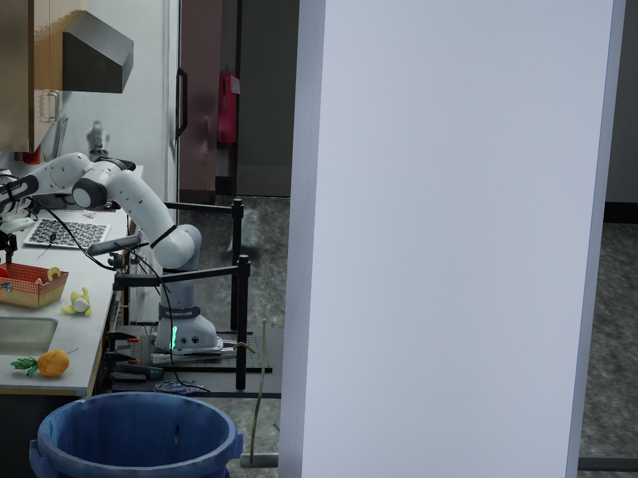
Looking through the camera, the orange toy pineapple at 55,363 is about 4.43 m away.
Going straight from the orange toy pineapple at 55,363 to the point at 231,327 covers 0.86 m.
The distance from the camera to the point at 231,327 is 5.14 m.
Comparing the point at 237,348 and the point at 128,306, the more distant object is the point at 128,306.
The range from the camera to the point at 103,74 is 6.00 m.
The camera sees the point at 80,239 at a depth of 5.91 m.
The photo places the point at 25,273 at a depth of 5.23 m.
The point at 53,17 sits 5.62 m from the camera.
